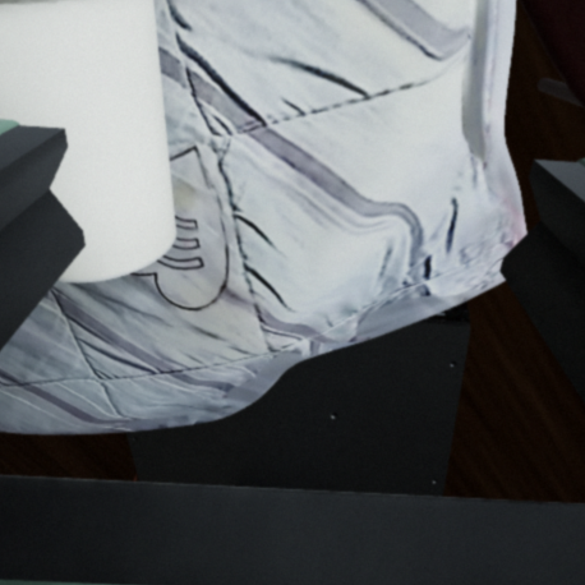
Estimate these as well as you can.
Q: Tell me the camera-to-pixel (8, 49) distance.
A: Approx. 12 centimeters.
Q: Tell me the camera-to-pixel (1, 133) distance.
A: Approx. 8 centimeters.
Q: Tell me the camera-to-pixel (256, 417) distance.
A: Approx. 79 centimeters.
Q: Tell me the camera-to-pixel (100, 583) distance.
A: Approx. 2 centimeters.
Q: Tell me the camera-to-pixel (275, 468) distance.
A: Approx. 84 centimeters.
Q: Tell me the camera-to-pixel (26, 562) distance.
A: Approx. 2 centimeters.
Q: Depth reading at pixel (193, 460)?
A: Approx. 88 centimeters.
